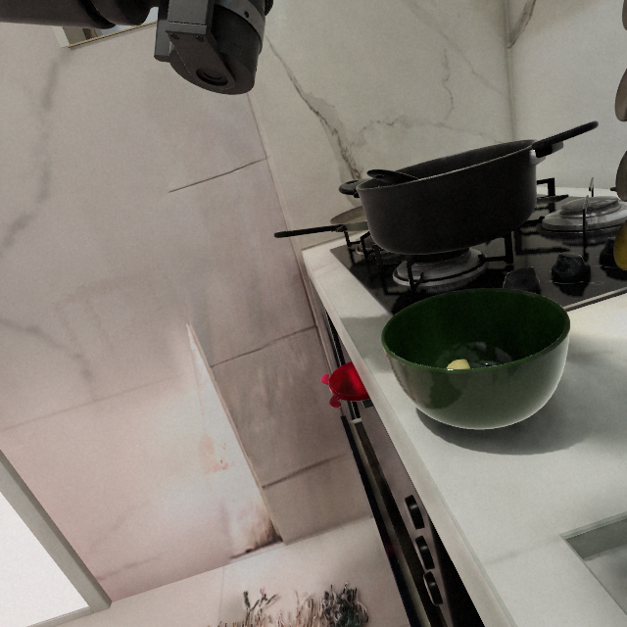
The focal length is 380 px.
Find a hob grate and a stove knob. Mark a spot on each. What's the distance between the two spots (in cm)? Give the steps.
Hob grate: pixel (484, 259), depth ≈ 53.7 cm
Stove knob: pixel (568, 269), depth ≈ 42.9 cm
Difference across the image ≈ 5.4 cm
Depth difference = 53.7 - 42.9 = 10.8 cm
Total distance = √(difference across the image² + depth difference²) = √(5.4² + 10.8²) = 12.1 cm
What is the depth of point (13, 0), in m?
0.302
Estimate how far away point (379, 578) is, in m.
1.144
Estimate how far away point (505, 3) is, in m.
0.854
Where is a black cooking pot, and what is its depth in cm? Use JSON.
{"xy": [465, 185], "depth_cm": 43.0}
